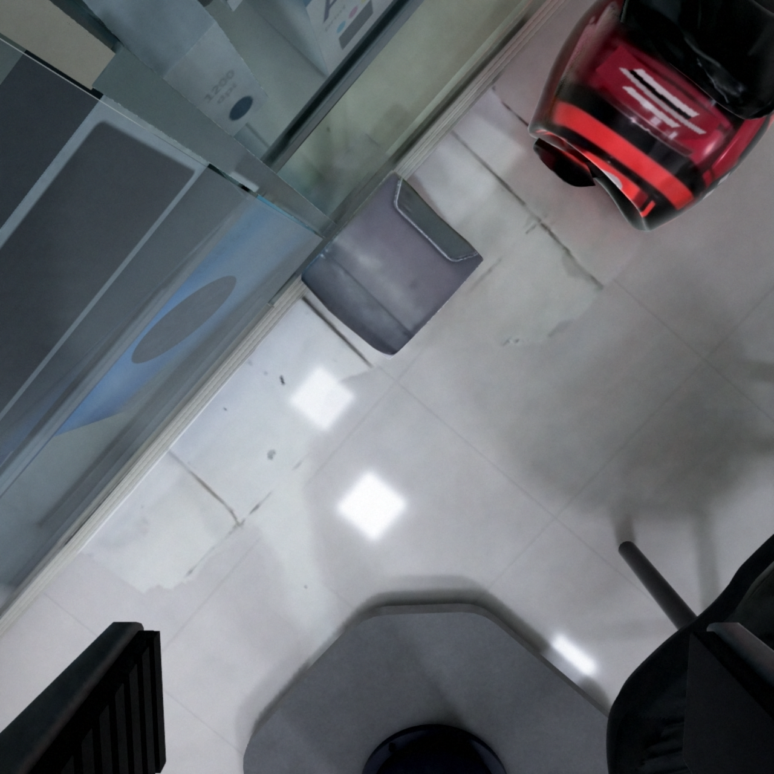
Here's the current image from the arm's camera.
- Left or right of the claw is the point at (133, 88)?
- Confirmed: left.
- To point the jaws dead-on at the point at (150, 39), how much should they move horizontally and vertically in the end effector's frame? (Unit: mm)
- It's 136 mm to the left and 202 mm up.
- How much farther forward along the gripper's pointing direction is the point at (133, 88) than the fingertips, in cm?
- Roughly 18.6 cm ahead of the tips.
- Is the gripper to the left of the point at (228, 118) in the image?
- no
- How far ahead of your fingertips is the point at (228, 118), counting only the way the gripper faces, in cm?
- Roughly 38.0 cm ahead of the tips.
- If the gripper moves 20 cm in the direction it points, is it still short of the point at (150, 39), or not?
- yes
